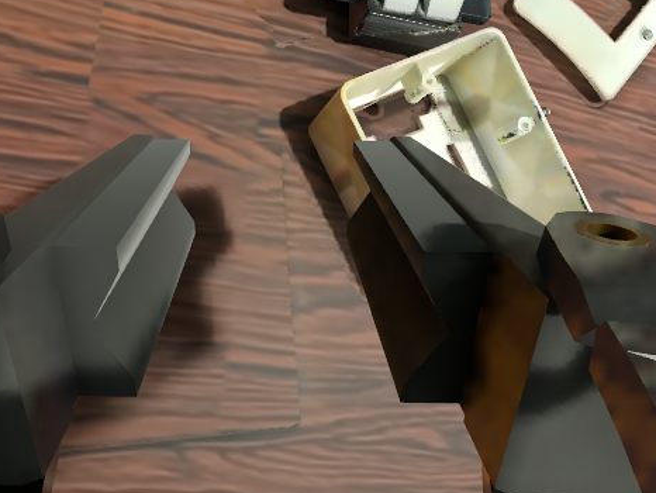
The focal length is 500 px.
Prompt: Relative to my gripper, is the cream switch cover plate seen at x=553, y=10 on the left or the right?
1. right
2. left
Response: 1

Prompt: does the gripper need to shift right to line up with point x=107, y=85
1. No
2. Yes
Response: 1

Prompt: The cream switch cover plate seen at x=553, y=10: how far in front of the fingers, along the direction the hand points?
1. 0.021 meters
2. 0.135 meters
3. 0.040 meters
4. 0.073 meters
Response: 2

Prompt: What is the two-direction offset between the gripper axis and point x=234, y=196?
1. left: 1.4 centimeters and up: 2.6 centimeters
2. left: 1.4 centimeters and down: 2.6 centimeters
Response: 2

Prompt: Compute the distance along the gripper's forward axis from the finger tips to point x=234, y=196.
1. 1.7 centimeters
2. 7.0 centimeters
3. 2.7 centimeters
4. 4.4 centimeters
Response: 2

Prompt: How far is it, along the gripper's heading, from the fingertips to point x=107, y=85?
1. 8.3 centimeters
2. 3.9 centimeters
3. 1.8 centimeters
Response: 1

